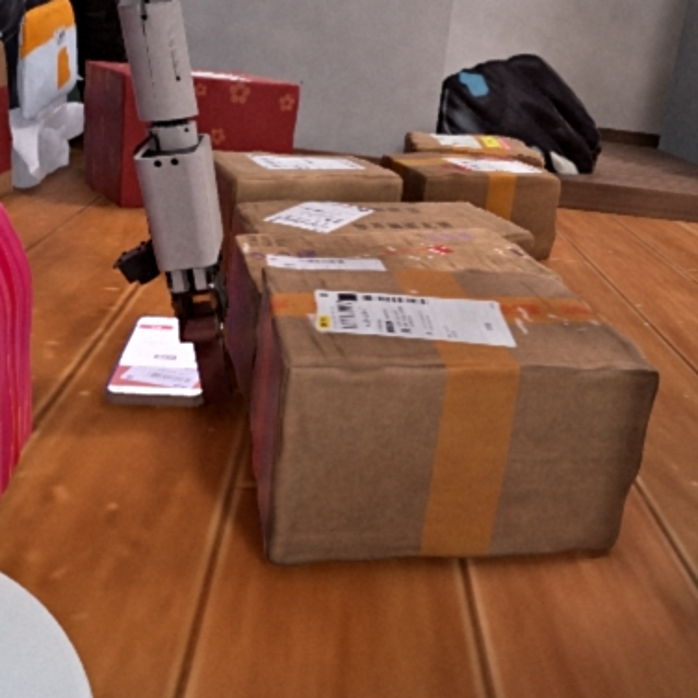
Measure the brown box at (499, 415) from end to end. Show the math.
True size ≈ 25.3 cm
Edges: (251, 415), (649, 415)
Size in the image = 649 - 251 = 398 px
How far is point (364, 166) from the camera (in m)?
1.018
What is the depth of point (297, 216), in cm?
84.0
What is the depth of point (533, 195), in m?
1.149
